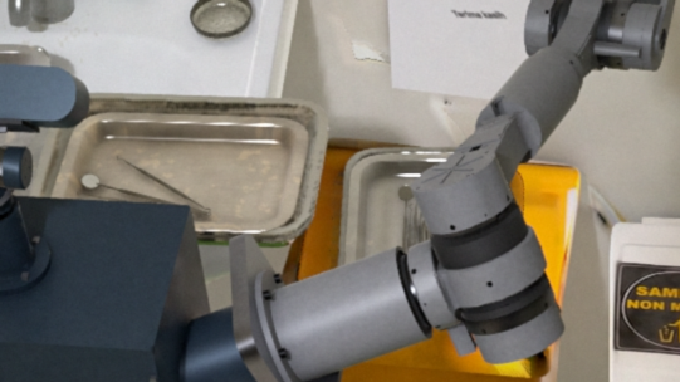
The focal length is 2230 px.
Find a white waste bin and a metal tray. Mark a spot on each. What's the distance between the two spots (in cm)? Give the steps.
White waste bin: pixel (676, 267), depth ~ 289.9 cm
Metal tray: pixel (241, 179), depth ~ 237.6 cm
Difference across the image ~ 53.2 cm
Depth difference = 289.9 - 237.6 = 52.3 cm
Total distance = sqrt(difference across the image**2 + depth difference**2) = sqrt(53.2**2 + 52.3**2) = 74.6 cm
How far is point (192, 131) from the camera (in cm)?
242.1
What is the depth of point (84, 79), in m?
2.680
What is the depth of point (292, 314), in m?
1.832
